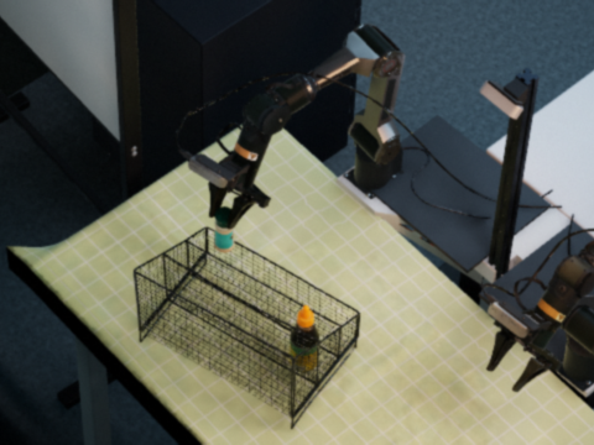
Prompt: Could you estimate how far the surface at column 514, row 365 is from the camera?
Response: 459 cm

Prompt: What's the distance to the black wire rack near column 192, row 271 from the camera position?
Response: 447 cm

Prompt: The surface at column 447, row 12: how much farther than the small seasoning bottle near column 227, row 245?
Response: 160 cm

Prompt: What's the length of the vector from the small seasoning bottle near column 227, row 245 to the surface at column 548, row 124?
Response: 79 cm

Prompt: Calculate the distance from the surface at column 447, row 12 to the black wire rack near column 192, row 271.
Response: 188 cm

Prompt: Depth of the surface at column 22, row 189 minus depth of the surface at column 130, row 367?
Response: 120 cm

Prompt: what is distance of the surface at column 548, row 124 to the camera
Response: 494 cm

Prompt: camera to the surface at column 6, row 409 distance pls
Response: 539 cm

